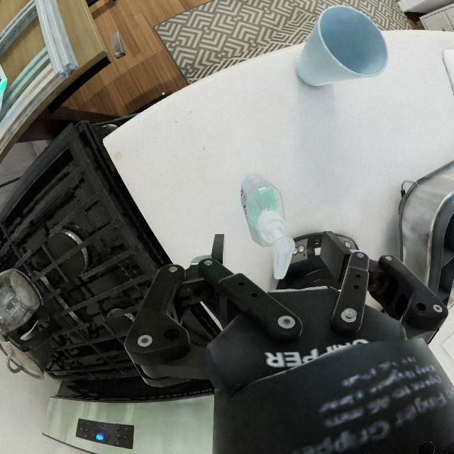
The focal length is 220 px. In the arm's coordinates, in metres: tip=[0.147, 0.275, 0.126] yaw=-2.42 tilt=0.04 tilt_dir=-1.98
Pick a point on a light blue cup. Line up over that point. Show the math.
Light blue cup: at (341, 47)
Where the gripper would land: (265, 222)
Error right in the image ≈ 0.126 m
Error up in the image ≈ 0.217 m
Image right, in the arm's axes = (cos(yaw), sin(yaw)) = (cos(-2.42), sin(-2.42)) = (-0.751, -0.661)
Image up, in the arm's axes = (-sin(yaw), cos(yaw)) = (0.661, -0.751)
Move = error right * image right + error up * image up = 0.126 * (-0.751, -0.661) + 0.217 * (0.661, -0.751) = (0.049, -0.246) m
Target = tip + move = (0.147, 0.275) + (0.049, -0.246) = (0.196, 0.029) m
Length of the move = sqrt(0.049^2 + (-0.246)^2) = 0.251 m
Already lined up (within 0.02 m)? 0.251 >= 0.02, so no
